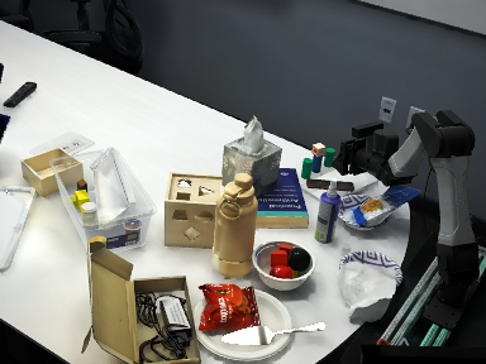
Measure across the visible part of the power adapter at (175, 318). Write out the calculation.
Real size ≈ 5.3 cm
Endpoints: (163, 321), (187, 316)
Apparent size = √((187 - 163)² + (321 - 316)²) = 25 px
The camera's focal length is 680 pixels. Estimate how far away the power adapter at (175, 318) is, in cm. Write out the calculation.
Distance = focal length · real size / apparent size = 680 · 5.3 / 25 = 144.2 cm
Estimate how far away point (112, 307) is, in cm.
143.1
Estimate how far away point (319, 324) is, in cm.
148.0
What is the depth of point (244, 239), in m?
1.58
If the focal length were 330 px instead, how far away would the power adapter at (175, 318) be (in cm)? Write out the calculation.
Distance = focal length · real size / apparent size = 330 · 5.3 / 25 = 70.0 cm
